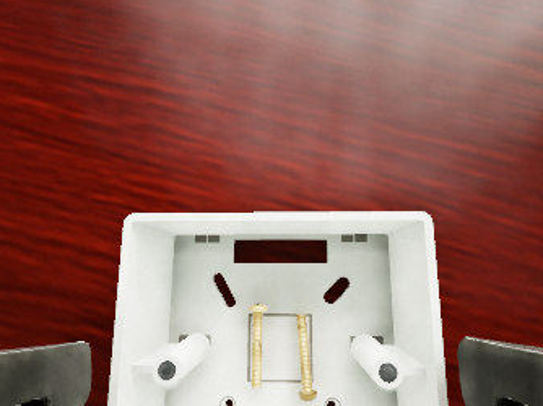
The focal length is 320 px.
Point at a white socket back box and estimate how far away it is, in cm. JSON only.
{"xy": [377, 351], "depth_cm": 9.2}
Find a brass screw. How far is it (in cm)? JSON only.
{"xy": [304, 345], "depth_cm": 10.9}
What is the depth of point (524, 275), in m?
0.118
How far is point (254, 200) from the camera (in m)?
0.126
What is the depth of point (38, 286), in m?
0.123
